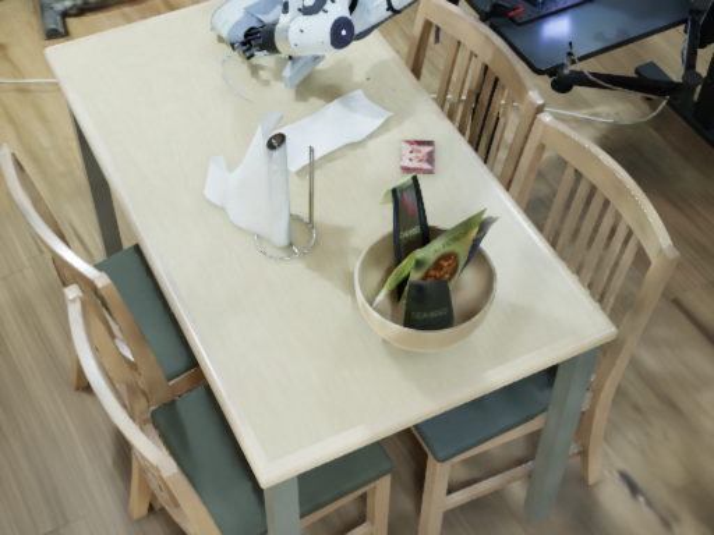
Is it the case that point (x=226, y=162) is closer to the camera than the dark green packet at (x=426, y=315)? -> No
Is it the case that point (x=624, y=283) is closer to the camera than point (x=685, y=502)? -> No
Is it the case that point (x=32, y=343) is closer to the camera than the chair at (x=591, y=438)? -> No
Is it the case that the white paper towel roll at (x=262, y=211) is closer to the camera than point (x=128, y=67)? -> Yes
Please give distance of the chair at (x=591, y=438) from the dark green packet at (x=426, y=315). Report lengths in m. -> 0.81 meters
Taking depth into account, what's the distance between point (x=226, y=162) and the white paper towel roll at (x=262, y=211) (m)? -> 0.25 meters
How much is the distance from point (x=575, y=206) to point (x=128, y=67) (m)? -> 1.08 meters
